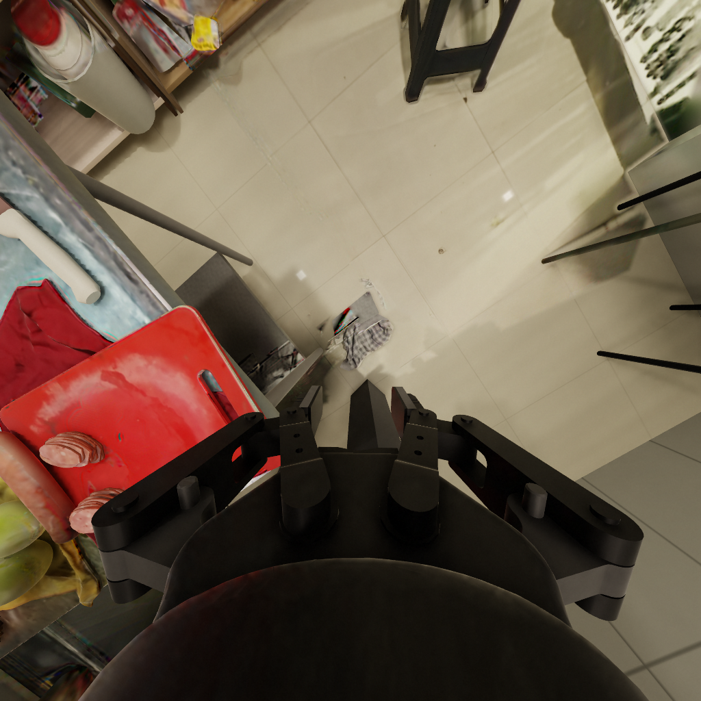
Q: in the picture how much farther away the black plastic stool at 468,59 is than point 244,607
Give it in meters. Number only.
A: 0.824
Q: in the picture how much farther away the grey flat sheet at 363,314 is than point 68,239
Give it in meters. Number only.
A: 0.868
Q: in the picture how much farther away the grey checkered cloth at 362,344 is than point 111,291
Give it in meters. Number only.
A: 0.889
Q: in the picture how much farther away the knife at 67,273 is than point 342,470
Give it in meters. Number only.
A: 0.195
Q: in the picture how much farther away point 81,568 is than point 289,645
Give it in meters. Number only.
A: 0.343
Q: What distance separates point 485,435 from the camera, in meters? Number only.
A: 0.088
